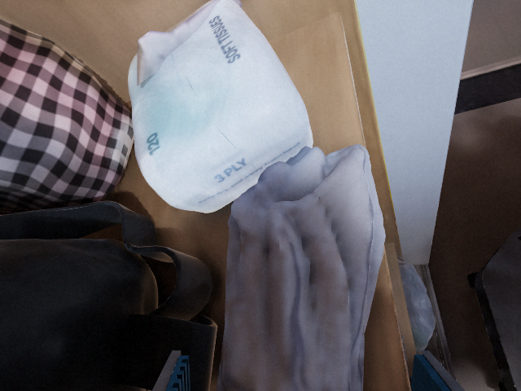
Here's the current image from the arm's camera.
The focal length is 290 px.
1. The white tissue pack is the target. How far do I shift sideways and vertically to align, in m?
0.048 m to the left and 0.103 m up to line up with the white tissue pack.
2. Relative to the gripper's current aim, how far over and up or down is the surface at 28,173, in m?
Shift it 0.192 m to the left and 0.072 m up.
3. Give the lateral move that would center the gripper on the surface at 369,344. Use m.
0.039 m to the right, more or less.
4. How far is the surface at 308,34 laterally from where the fingertips are, in m?
0.026 m to the right or so.
5. Measured only along the gripper's pointing direction, how far away from the fingertips is the white tissue pack, in m?
Around 0.063 m to go.
6. how far is the surface at 28,173 in front of gripper along the direction its pointing
Use m.
It's 0.114 m.
